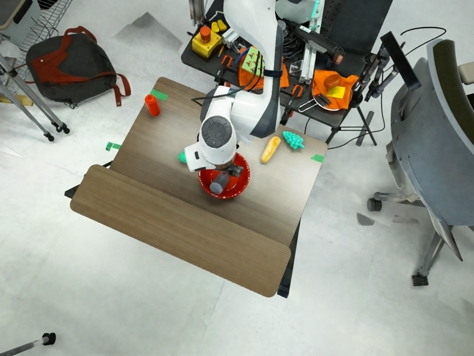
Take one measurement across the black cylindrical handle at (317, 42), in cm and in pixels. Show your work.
Real size ≈ 21.9 cm
Edges: (292, 21), (340, 62)
Apparent size = √((340 − 292)² + (62 − 21)²) = 63 px
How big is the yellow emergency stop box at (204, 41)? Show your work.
Real size ≈ 10.2 cm
Edges: (193, 33), (217, 51)
Apparent size = √((217 − 193)² + (51 − 33)²) = 30 px
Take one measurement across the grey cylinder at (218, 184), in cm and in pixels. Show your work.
Real size ≈ 7.2 cm
Edges: (212, 192), (226, 174)
Apparent size = √((226 − 212)² + (192 − 174)²) = 23 px
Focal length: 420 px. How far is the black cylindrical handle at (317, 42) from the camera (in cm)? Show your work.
Distance = focal length × real size / apparent size = 420 × 21.9 / 63 = 146.0 cm
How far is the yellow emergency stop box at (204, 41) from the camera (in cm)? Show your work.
Distance = focal length × real size / apparent size = 420 × 10.2 / 30 = 142.8 cm
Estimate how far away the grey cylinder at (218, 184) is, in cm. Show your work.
Distance = focal length × real size / apparent size = 420 × 7.2 / 23 = 131.5 cm
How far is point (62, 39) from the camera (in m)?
2.085
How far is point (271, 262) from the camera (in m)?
1.151
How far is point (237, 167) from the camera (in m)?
1.170
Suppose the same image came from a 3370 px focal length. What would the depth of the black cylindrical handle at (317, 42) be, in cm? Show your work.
Distance = focal length × real size / apparent size = 3370 × 21.9 / 63 = 1171.5 cm
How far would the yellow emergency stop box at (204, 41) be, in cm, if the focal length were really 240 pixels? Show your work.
Distance = focal length × real size / apparent size = 240 × 10.2 / 30 = 81.6 cm
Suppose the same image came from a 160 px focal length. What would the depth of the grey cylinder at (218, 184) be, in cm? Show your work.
Distance = focal length × real size / apparent size = 160 × 7.2 / 23 = 50.1 cm
